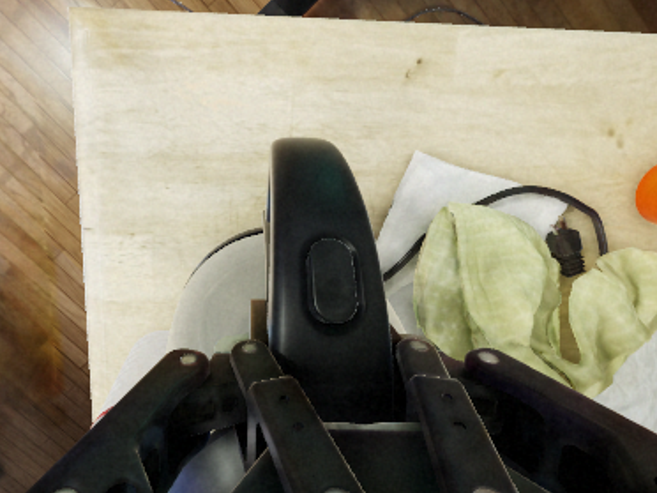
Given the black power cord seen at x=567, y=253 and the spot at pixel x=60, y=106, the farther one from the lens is the spot at pixel x=60, y=106.
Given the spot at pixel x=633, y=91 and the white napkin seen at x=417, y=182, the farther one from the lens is the spot at pixel x=633, y=91.
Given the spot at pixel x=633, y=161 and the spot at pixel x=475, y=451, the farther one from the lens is the spot at pixel x=633, y=161.
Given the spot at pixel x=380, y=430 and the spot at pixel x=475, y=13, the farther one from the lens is the spot at pixel x=475, y=13.
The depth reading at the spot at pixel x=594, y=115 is 14.1 inches.
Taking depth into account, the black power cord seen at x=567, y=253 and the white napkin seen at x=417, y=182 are 5.8 inches apart.
